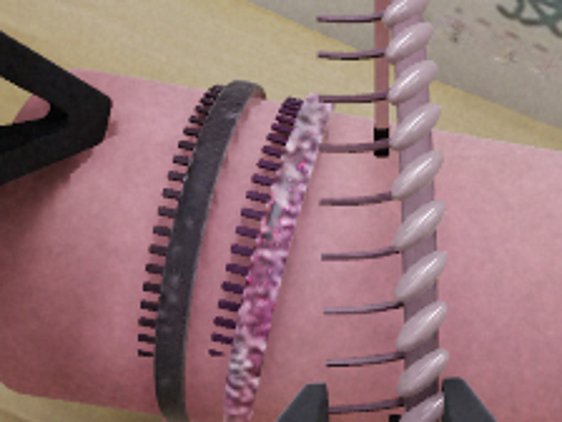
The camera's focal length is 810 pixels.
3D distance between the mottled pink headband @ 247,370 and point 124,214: 6 centimeters
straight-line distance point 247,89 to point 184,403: 10 centimeters
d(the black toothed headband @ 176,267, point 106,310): 3 centimeters
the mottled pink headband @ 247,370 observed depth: 25 centimeters
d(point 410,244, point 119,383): 18 centimeters
